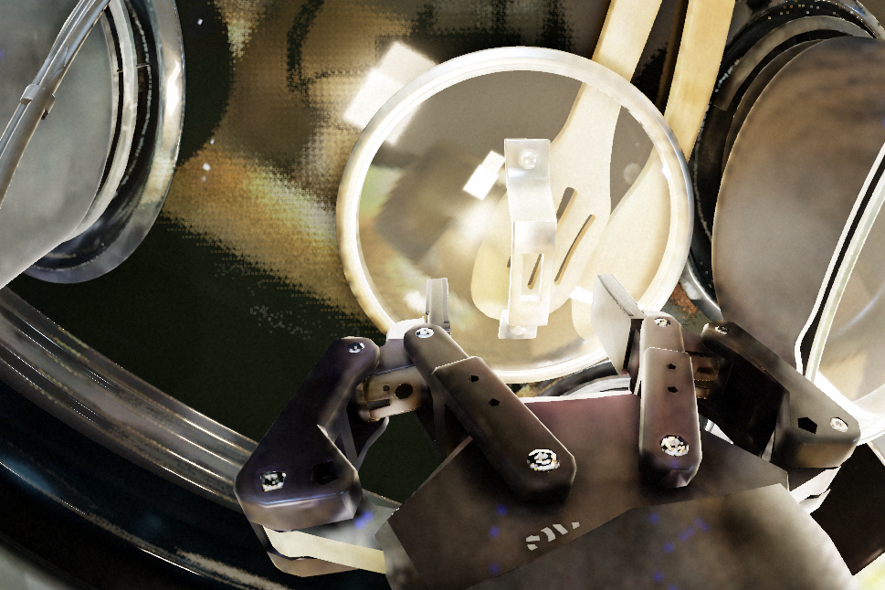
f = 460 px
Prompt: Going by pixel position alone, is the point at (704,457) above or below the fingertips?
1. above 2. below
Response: 2.

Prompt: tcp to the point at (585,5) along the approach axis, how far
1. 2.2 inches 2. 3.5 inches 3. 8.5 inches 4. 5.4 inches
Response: 1.

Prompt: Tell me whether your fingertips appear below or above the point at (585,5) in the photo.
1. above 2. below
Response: 2.

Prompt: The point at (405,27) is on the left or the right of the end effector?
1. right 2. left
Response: 2.

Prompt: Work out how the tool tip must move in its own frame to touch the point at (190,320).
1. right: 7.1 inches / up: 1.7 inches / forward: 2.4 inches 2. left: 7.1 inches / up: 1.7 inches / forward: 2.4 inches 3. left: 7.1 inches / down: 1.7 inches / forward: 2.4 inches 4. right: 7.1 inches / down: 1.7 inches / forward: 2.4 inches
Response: 3.

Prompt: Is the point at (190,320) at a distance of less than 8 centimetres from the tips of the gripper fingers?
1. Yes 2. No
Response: 2.

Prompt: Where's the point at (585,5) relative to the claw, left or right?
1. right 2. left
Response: 1.

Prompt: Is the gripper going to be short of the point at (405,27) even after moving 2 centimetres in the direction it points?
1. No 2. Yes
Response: 2.

